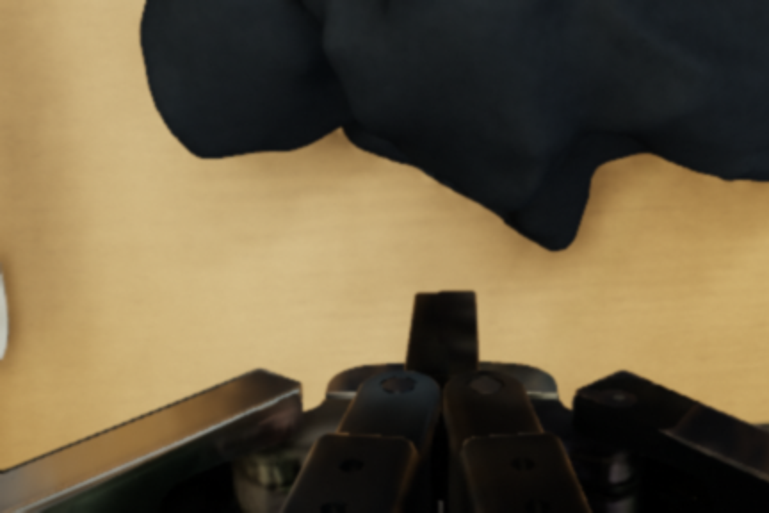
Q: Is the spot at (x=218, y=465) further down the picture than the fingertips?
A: Yep.
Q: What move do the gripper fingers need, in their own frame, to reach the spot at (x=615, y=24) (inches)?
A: 1.4 in right, 2.2 in up and 1.5 in forward.
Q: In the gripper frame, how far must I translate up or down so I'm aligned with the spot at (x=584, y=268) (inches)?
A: 0.9 in down.
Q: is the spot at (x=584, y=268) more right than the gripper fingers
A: Yep.
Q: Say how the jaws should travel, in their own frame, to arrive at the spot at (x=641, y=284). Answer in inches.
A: 2.2 in right, 1.1 in down and 4.3 in forward.
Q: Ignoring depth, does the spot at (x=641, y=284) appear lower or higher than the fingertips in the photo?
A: Higher.
